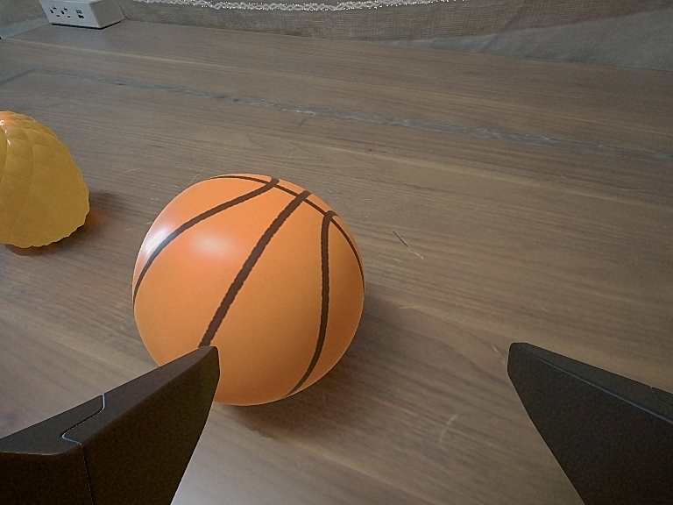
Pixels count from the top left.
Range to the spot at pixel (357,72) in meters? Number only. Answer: 0.545
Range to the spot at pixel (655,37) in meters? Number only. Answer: 0.512
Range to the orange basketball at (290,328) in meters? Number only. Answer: 0.146
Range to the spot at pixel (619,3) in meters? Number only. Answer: 0.500
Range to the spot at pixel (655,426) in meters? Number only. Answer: 0.064
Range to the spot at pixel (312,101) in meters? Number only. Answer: 0.482
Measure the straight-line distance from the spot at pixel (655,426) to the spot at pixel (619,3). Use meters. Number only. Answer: 0.664
